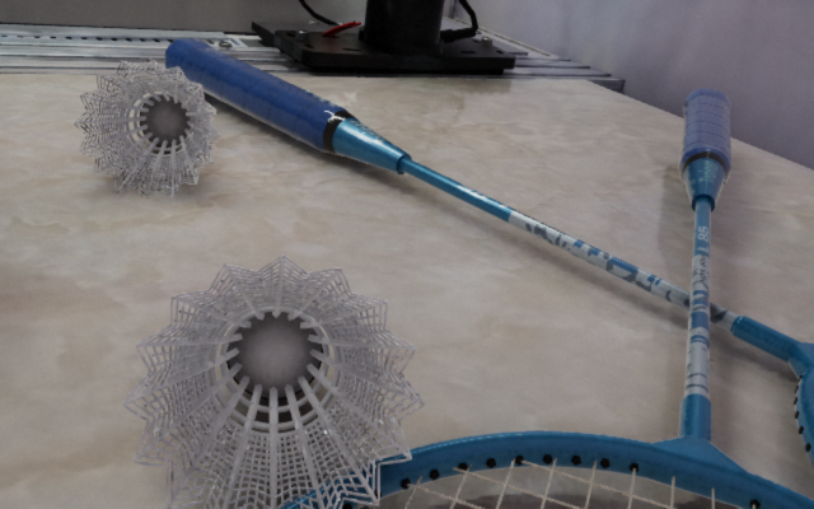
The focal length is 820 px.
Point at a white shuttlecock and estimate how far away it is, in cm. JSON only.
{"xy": [164, 112], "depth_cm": 40.8}
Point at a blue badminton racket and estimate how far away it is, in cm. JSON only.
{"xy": [324, 135], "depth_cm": 43.0}
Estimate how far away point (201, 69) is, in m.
0.50
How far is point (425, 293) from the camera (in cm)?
31.2
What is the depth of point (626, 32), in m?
0.77
